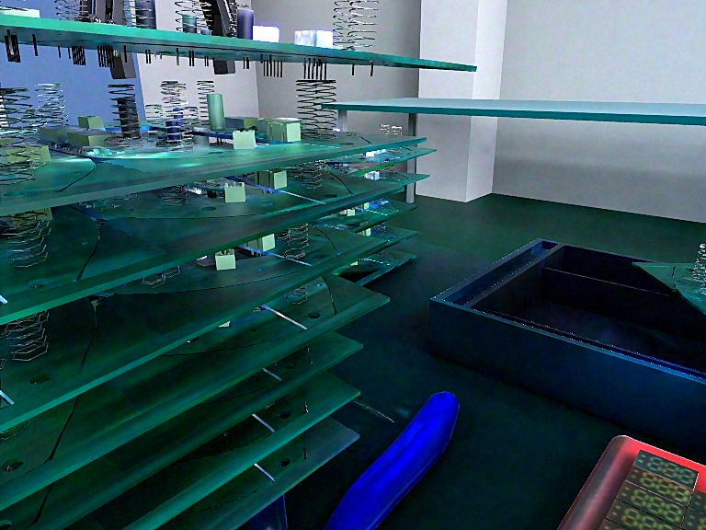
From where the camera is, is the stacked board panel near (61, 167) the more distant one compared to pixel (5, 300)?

yep

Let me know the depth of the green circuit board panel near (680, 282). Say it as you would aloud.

two hundred ninety-one millimetres

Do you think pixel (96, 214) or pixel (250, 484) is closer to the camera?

pixel (96, 214)

